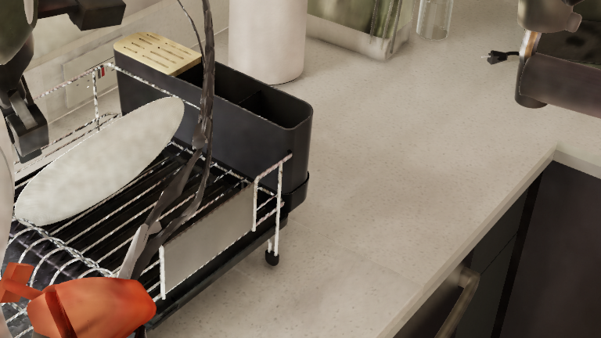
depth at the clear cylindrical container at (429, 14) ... 1.66 meters
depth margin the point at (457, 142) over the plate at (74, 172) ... 0.46 meters
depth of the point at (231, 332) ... 1.07 meters
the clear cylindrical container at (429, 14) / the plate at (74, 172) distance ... 0.88 meters
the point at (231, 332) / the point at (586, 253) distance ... 0.75 meters
